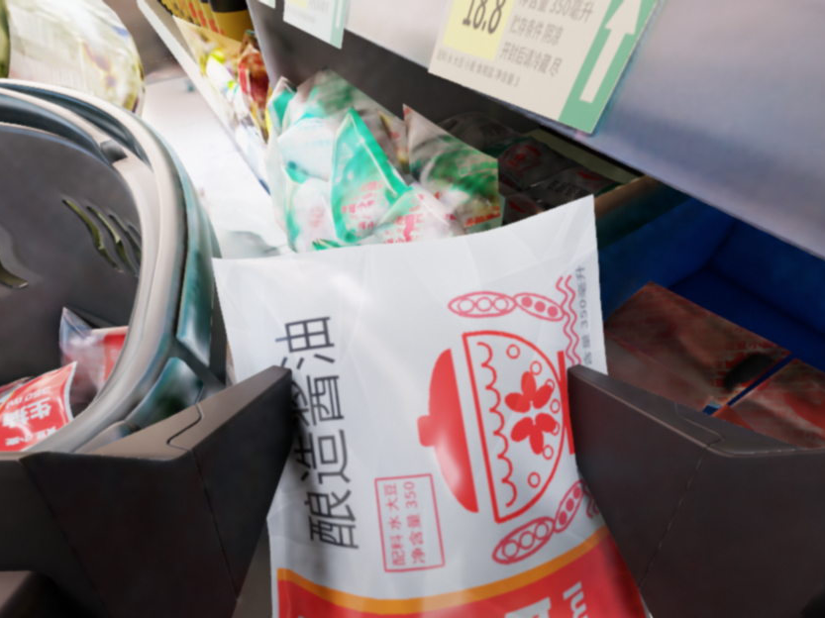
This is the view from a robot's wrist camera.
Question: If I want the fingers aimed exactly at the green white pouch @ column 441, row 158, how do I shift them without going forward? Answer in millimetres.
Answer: right: 30 mm, up: 59 mm

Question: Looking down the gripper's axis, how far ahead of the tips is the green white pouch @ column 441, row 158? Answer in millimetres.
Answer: 223 mm

